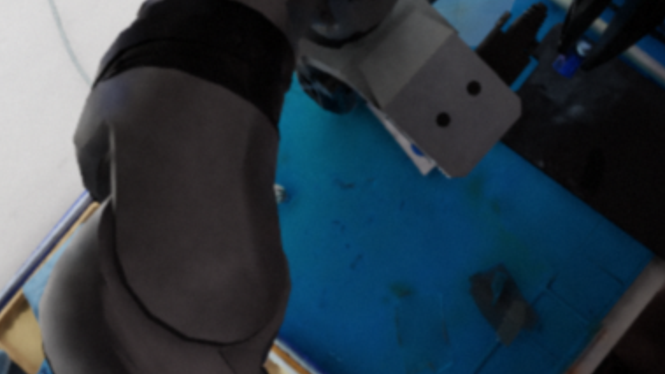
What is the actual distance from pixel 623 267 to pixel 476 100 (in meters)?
0.144

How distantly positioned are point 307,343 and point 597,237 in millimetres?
151

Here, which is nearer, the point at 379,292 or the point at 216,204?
the point at 216,204

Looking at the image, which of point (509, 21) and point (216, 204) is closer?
point (216, 204)

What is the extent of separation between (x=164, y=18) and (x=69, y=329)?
117 millimetres

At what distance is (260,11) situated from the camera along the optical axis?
50.0 centimetres

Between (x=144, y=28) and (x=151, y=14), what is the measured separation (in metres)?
0.011

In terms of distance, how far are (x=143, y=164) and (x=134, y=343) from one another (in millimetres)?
57

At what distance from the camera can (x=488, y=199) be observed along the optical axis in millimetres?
727

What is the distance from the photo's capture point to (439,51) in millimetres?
616

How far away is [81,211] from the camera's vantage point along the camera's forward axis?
2.414 feet

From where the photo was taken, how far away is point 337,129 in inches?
29.19

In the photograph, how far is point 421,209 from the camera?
728 millimetres

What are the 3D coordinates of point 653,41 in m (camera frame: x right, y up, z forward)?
(0.162, 0.074, 0.741)

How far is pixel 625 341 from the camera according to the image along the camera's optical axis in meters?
1.081

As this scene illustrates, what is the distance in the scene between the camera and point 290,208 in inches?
28.87

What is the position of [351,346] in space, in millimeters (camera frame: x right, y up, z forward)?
(9, -78, 714)

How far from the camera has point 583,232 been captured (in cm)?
72.0

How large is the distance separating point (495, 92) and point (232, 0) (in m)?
0.166

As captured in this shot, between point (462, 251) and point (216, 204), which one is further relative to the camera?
point (462, 251)

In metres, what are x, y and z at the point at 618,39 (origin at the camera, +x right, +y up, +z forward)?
(0.130, 0.067, 0.668)
